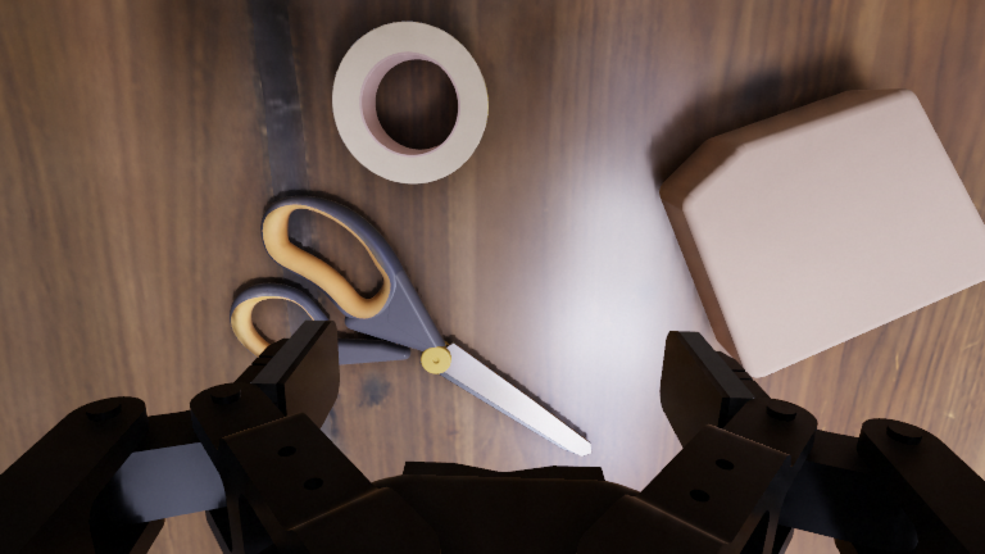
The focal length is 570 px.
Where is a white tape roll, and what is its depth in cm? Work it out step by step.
Pixel: (352, 99)
Endpoints: (410, 22), (410, 183)
Size in the image = 183 − 22 = 161 px
Physical size ≈ 6.3 cm
Distance = focal length × physical size ÷ size in the image = 570 × 6.3 ÷ 161 = 22.3 cm
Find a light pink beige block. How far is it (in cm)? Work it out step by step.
Pixel: (843, 193)
Endpoints: (777, 114), (870, 329)
Size in the image = √((870 − 777)² + (329 − 114)²) = 234 px
Physical size ≈ 10.0 cm
Distance = focal length × physical size ÷ size in the image = 570 × 10.0 ÷ 234 = 24.4 cm
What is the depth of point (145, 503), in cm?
9.9
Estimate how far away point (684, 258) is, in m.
0.279
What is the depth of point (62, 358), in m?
0.296
